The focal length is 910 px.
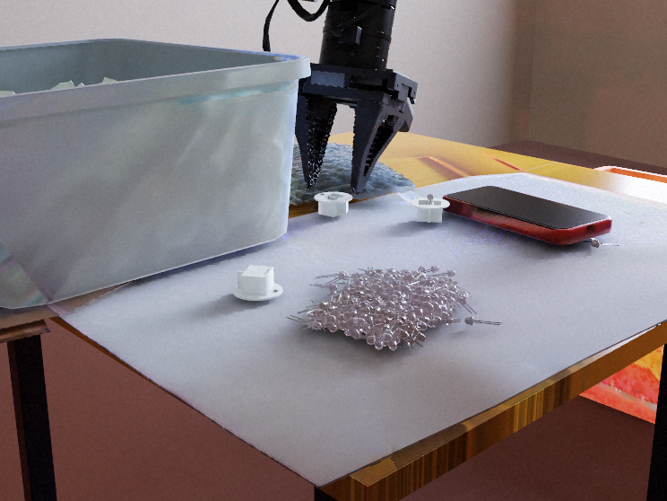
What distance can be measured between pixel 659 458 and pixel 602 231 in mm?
261

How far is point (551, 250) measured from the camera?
685mm

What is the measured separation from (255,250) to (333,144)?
11.68 inches

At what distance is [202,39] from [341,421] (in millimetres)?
2166

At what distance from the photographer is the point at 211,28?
8.133 feet

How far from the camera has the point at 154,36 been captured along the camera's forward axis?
2.382 meters

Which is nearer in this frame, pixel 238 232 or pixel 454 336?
pixel 454 336

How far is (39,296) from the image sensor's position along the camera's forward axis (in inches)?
22.32

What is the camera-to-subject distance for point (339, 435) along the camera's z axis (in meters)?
0.427

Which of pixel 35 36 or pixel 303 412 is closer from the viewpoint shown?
pixel 303 412

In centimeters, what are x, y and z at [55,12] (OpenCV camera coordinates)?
(-68.0, -58.1, 220.3)

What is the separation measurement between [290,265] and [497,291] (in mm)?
148

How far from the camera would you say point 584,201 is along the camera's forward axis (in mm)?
814

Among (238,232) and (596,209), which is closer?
(238,232)

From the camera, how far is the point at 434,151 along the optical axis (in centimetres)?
101.9

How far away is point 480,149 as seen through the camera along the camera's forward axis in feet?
3.372

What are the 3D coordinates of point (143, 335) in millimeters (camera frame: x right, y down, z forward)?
(-112, 50, 536)
